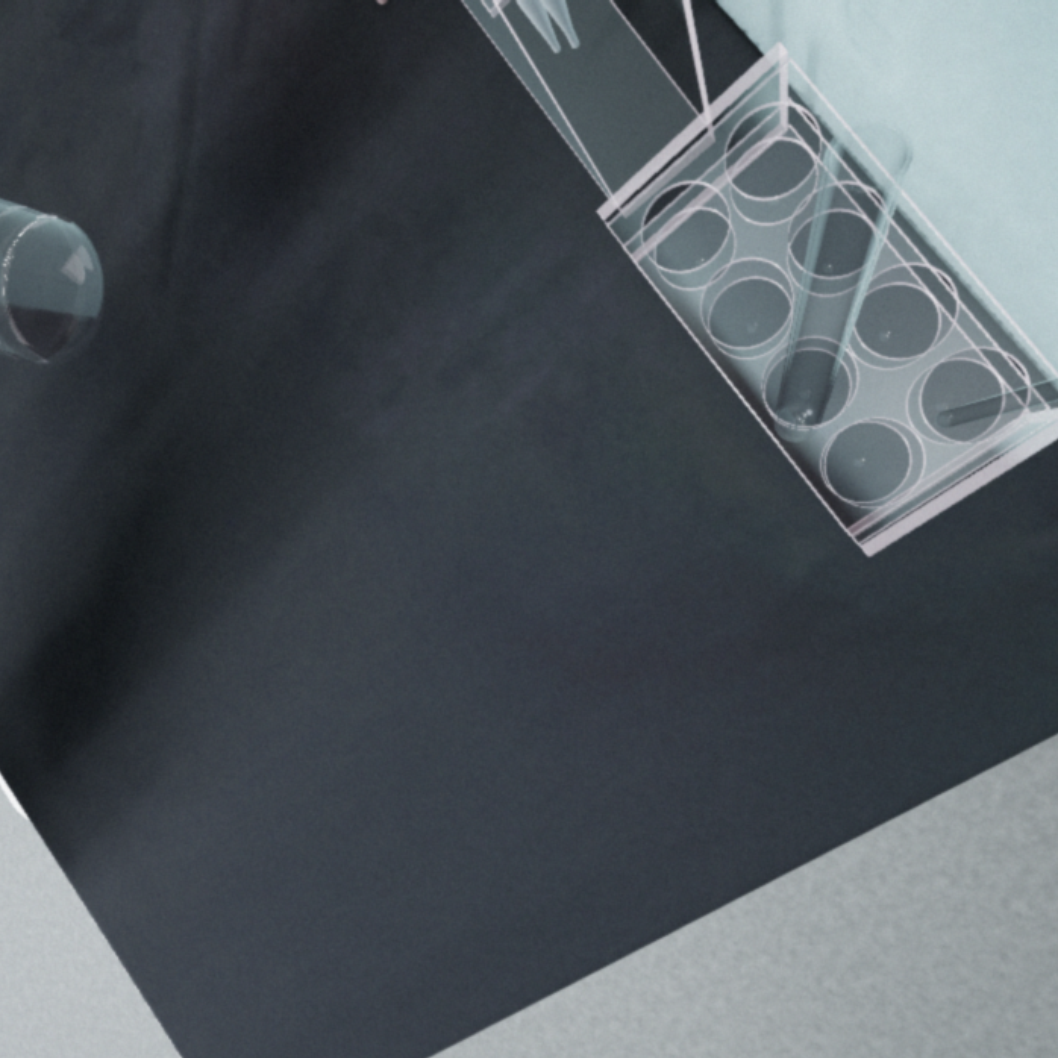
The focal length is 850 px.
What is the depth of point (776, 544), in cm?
36.7
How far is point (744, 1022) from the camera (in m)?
1.156
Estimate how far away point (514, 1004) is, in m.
0.449
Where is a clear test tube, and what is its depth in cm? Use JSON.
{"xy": [855, 212], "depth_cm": 19.1}
